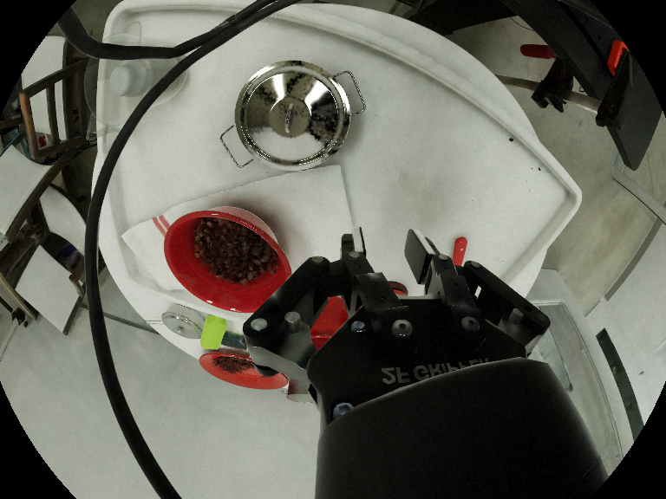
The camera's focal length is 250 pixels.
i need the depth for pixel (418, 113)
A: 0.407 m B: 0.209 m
B
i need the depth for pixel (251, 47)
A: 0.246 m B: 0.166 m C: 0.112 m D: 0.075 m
B
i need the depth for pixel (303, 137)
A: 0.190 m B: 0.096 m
A
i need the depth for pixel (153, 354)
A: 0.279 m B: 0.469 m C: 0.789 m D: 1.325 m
C
